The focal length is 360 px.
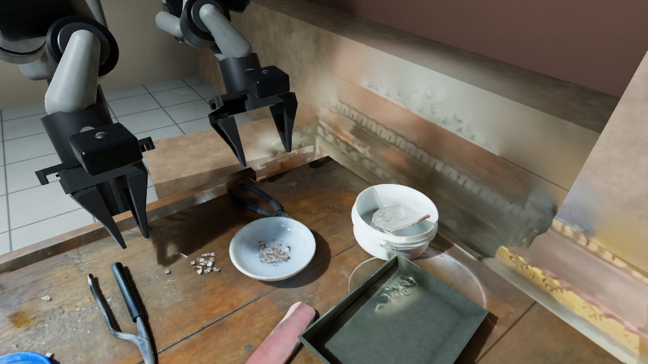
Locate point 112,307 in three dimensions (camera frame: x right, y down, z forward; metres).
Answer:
(-0.223, 0.132, 0.381)

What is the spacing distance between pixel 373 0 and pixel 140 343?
201.0cm

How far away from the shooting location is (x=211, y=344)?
354mm

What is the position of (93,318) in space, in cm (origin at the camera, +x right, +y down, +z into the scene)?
(-23.6, 14.0, 37.1)

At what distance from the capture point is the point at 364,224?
437 mm

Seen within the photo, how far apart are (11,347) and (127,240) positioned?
150mm

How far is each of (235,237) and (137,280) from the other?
0.118 m

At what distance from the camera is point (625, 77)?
1190 millimetres

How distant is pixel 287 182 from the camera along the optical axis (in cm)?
57.4

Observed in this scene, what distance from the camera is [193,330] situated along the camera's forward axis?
364 millimetres

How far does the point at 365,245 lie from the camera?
0.455 metres

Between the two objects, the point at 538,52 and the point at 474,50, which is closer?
the point at 538,52

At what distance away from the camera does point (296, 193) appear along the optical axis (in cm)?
55.4

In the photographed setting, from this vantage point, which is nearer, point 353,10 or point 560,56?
point 560,56

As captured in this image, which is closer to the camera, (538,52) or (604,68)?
(604,68)

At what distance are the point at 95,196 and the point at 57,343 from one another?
14.7cm

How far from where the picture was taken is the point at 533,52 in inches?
54.71

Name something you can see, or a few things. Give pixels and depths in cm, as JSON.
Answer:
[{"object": "long nose pliers", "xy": [147, 356], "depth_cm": 33.5}, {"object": "black handled pliers", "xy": [241, 201], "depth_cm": 51.9}, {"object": "metal tray", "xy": [390, 317], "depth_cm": 38.3}, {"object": "white bowl", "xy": [297, 238], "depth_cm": 45.4}]
